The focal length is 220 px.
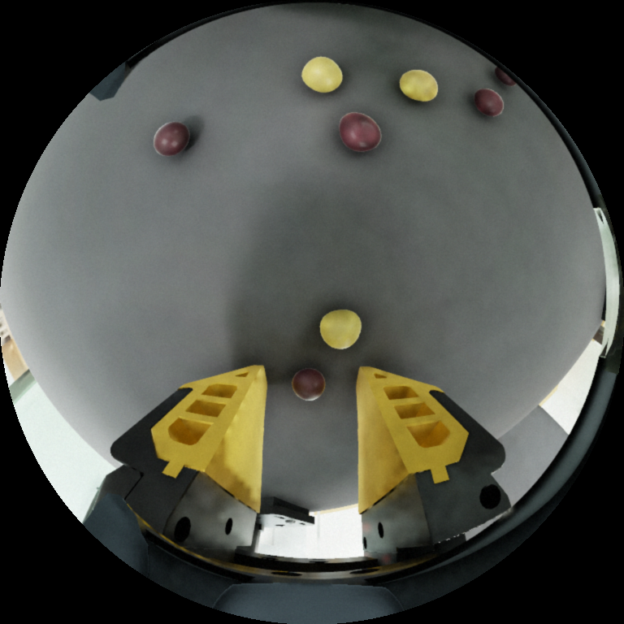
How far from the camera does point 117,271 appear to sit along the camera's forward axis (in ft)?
0.25

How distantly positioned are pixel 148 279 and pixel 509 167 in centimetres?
17.7

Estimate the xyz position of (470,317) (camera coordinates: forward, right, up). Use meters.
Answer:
(0.084, 0.076, -0.003)

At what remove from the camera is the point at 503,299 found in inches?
3.13

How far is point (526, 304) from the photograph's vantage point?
0.263ft

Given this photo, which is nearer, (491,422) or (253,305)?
(253,305)

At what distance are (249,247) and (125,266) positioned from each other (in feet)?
0.22

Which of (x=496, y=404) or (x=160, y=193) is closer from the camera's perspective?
(x=160, y=193)

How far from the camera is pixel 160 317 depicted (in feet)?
0.28

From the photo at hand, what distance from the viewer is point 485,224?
67 millimetres

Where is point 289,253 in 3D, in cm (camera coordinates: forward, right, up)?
(7.4, -0.8, 2.1)

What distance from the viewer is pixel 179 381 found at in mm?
100

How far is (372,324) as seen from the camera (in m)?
0.09

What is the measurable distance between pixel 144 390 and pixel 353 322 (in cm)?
13.8

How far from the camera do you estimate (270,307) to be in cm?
8.2

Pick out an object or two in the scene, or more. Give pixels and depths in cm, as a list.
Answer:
- dark red ball [313, 387]: 8.2 cm

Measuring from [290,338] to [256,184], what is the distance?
0.199 feet

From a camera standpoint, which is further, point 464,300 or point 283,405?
point 283,405
